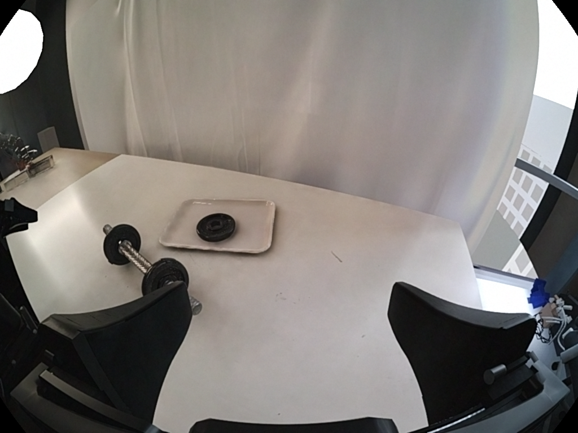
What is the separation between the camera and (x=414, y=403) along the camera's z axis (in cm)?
23.0

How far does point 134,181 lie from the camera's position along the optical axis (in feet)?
2.42

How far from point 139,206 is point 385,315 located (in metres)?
0.70

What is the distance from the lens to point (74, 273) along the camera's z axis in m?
0.38

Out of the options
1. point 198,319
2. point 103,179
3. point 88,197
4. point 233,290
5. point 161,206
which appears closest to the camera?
point 198,319

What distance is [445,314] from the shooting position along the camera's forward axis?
63mm

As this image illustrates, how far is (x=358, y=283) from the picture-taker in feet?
1.39

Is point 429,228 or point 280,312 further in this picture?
point 429,228

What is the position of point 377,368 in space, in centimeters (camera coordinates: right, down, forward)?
(13.4, 23.0, 28.5)

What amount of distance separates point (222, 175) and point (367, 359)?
68.5 centimetres

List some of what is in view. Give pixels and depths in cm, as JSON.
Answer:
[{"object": "silver dumbbell bar", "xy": [132, 255], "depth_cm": 37.5}, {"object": "black plate", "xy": [113, 252], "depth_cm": 38.9}, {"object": "white tray", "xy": [244, 215], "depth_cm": 57.9}]

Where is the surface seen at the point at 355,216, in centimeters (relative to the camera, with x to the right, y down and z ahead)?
(17.5, -0.1, 59.7)

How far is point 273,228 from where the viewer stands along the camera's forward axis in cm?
55.0

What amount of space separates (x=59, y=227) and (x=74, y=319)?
829 millimetres

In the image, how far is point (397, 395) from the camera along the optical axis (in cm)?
24.5

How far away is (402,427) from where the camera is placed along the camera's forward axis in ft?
0.67

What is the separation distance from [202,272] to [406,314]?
415mm

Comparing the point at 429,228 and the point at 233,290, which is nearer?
the point at 233,290
